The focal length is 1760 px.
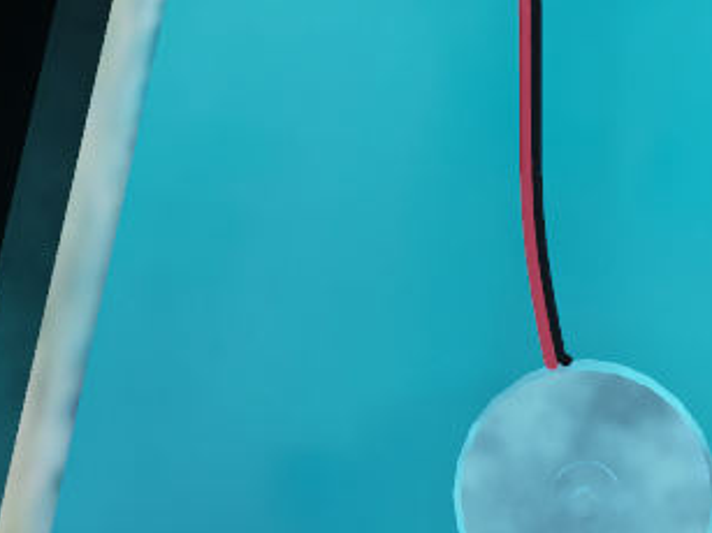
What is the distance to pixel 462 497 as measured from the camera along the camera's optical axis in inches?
6.27

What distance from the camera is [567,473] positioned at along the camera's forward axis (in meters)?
0.16

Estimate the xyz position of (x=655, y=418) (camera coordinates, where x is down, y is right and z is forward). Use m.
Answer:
(0.014, 0.027, 0.157)

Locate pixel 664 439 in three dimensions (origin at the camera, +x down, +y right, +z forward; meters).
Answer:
(0.016, 0.028, 0.157)

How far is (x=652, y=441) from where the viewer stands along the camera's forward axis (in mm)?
157

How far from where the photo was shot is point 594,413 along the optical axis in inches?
6.21

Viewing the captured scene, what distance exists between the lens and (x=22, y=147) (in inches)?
35.76

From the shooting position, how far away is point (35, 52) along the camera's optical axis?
89.8 cm

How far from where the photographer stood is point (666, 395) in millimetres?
158

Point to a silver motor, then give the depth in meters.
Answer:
(569, 453), 0.158 meters

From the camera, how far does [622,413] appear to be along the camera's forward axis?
15.7 cm
